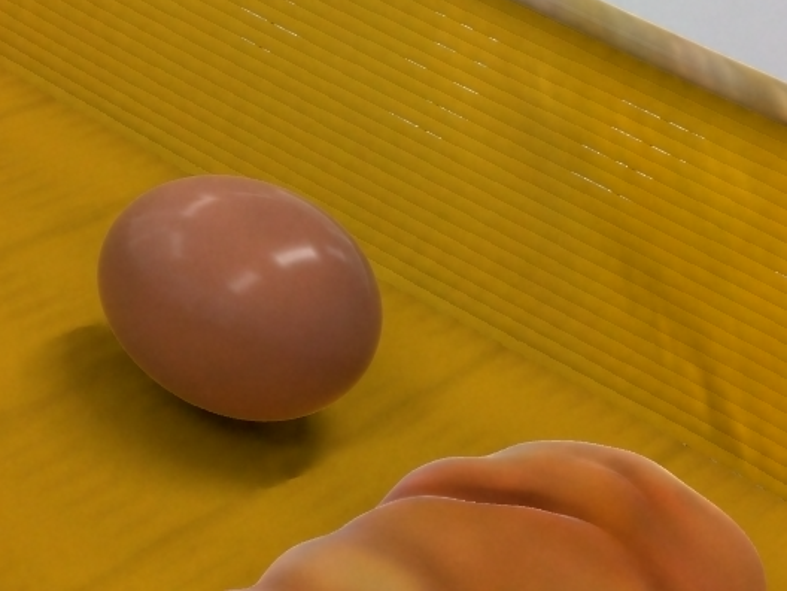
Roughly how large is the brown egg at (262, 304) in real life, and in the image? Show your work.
True span: about 5.6 cm
Edge pixels: (99, 250), (378, 343)
Span in the image = sqrt((378 - 99)^2 + (343 - 250)^2) = 294 px
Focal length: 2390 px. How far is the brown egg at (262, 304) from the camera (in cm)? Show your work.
Depth = focal length * true span / span in the image = 2390 * 5.6 / 294 = 45.5 cm
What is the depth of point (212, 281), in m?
0.43
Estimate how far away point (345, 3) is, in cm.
53.6
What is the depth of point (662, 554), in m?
0.38
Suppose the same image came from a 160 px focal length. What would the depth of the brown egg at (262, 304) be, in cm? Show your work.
Depth = focal length * true span / span in the image = 160 * 5.6 / 294 = 3.0 cm
